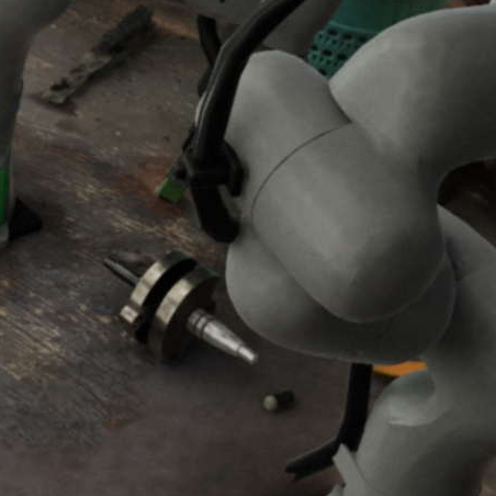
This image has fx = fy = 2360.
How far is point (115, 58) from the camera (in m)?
2.77
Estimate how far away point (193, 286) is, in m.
2.32
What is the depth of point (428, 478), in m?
2.00
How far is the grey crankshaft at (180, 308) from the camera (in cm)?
250.6
